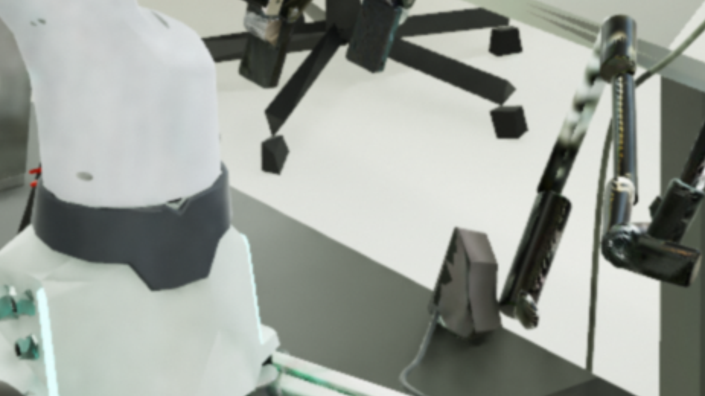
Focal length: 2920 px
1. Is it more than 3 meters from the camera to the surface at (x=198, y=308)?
no
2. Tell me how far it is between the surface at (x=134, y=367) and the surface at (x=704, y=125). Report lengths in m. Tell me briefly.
roughly 0.39 meters
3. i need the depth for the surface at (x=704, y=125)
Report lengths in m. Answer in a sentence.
I'd estimate 1.83 meters.
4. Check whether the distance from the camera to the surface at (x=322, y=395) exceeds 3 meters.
no
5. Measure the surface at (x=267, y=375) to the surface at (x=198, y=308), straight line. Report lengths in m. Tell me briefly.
Best guess: 0.10 meters.
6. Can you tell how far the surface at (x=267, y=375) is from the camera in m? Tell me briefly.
1.86 meters or so.
